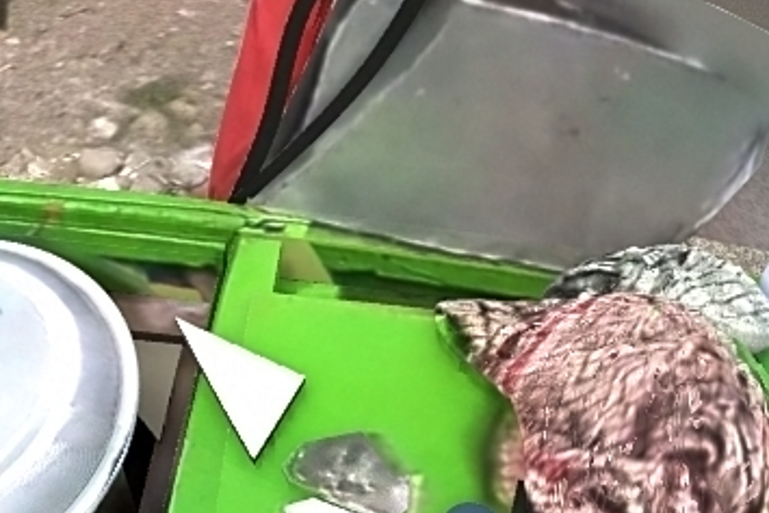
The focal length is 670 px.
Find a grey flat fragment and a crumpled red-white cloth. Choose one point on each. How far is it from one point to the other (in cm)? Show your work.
Grey flat fragment: pixel (360, 481), depth: about 33.5 cm
Crumpled red-white cloth: pixel (655, 423), depth: about 31.0 cm
Difference in the image plane: about 15.1 cm
Depth difference = 33.5 - 31.0 = 2.5 cm
Straight-line distance = sqrt(difference in the image plane^2 + depth difference^2) = sqrt(15.1^2 + 2.5^2) = 15.3 cm
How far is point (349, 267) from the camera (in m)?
0.500
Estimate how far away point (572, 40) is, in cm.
49.8
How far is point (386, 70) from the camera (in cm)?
48.7
